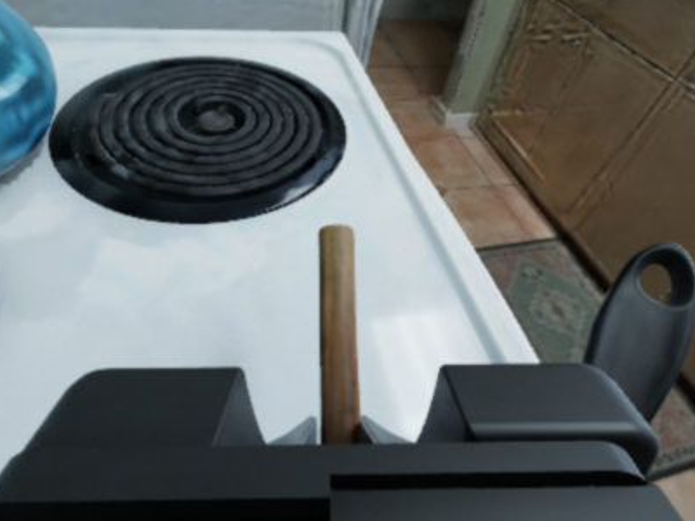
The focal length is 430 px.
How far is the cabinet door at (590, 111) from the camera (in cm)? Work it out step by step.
Physical size ≈ 51.9 cm
Opposite edges: (540, 176), (635, 55)
Size in the image = sqrt((635 - 540)^2 + (176 - 55)^2) = 154 px
Distance = focal length * physical size / size in the image = 430 * 51.9 / 154 = 144.9 cm
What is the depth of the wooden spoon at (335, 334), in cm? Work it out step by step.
Physical size ≈ 1.3 cm
Opposite edges: (319, 334), (356, 334)
Size in the image = 356 - 319 = 37 px
Distance = focal length * physical size / size in the image = 430 * 1.3 / 37 = 15.1 cm
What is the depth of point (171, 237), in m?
0.29
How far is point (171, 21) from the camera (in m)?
0.67
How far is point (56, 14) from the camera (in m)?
0.62
